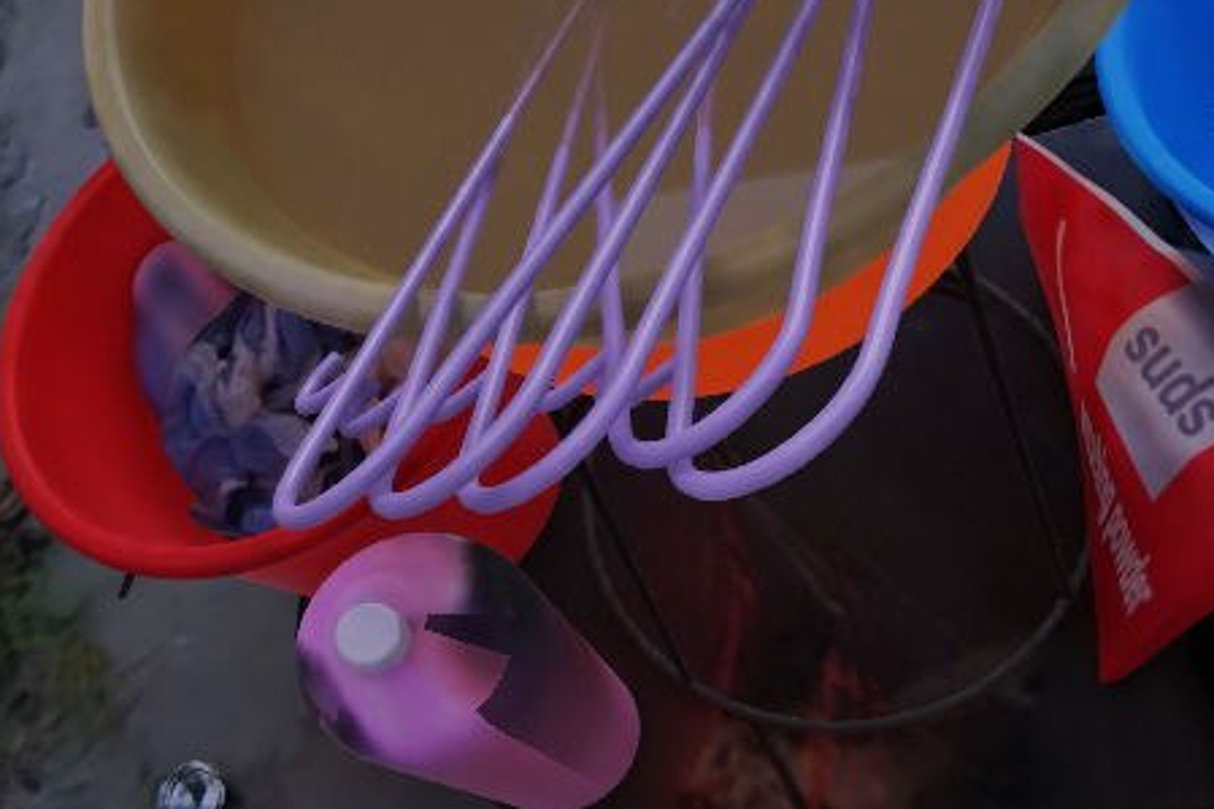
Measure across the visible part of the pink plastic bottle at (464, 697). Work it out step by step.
Actual size ≈ 11.9 cm
Edge pixels: (439, 781), (508, 557)
Size in pixels = √((508 − 439)² + (781 − 557)²) = 234 px
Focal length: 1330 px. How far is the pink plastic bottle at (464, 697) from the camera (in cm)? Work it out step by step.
Distance = focal length × actual size ÷ size in pixels = 1330 × 11.9 ÷ 234 = 67.6 cm
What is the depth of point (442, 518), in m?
0.802
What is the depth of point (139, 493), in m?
0.856
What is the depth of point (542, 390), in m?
0.270
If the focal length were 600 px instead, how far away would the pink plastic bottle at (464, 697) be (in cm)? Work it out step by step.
Distance = focal length × actual size ÷ size in pixels = 600 × 11.9 ÷ 234 = 30.5 cm
